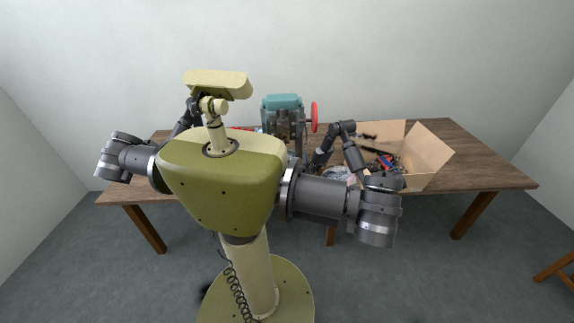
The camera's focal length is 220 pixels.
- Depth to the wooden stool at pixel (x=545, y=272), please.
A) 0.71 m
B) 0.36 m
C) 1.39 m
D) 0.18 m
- C) 1.39 m
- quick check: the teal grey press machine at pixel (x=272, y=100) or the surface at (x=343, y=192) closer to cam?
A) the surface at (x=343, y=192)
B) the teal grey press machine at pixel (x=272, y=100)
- A) the surface at (x=343, y=192)
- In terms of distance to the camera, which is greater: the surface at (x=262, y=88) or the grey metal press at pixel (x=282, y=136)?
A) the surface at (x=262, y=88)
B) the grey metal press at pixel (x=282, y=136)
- A) the surface at (x=262, y=88)
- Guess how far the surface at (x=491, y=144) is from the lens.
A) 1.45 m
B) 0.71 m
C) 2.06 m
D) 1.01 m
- C) 2.06 m
